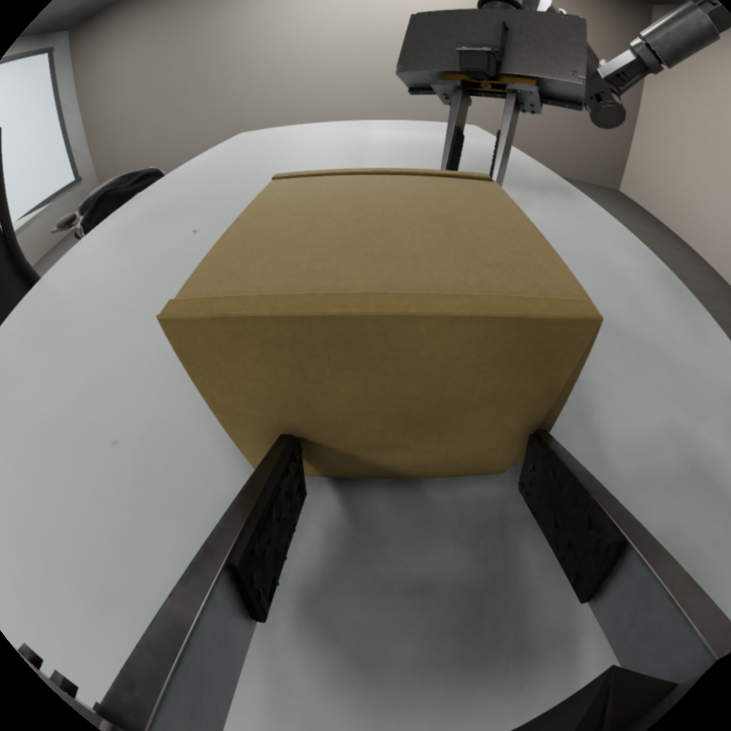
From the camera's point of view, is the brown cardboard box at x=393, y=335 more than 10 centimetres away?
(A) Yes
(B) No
B
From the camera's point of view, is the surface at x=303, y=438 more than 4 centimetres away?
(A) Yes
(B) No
A
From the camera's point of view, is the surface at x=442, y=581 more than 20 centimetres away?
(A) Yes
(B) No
B
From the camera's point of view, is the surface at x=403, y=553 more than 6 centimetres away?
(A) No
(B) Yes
B
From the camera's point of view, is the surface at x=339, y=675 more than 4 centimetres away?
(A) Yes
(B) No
A
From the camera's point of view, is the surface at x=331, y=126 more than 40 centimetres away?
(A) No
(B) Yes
B
